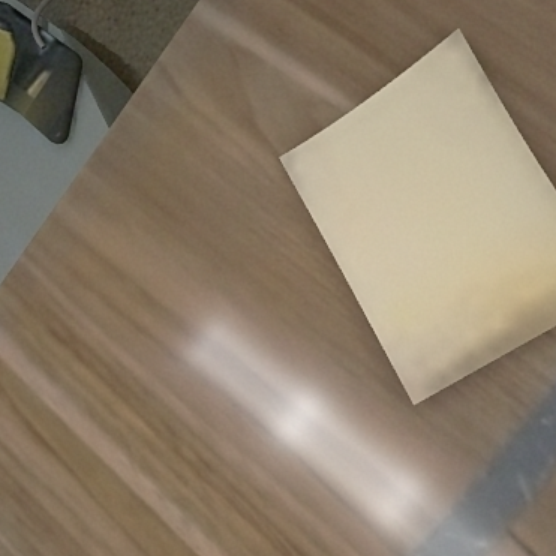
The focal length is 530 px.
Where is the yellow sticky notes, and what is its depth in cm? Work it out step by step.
Pixel: (459, 206)
Edge pixels: (363, 102), (518, 346)
Apparent span = √((518 − 363)² + (346 − 102)²) = 289 px
Physical span ≈ 10.5 cm
Depth = focal length × physical span ÷ apparent span = 530 × 10.5 ÷ 289 = 19.3 cm
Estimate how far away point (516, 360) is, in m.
0.19
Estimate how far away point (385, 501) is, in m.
0.20
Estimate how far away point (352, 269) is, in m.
0.20
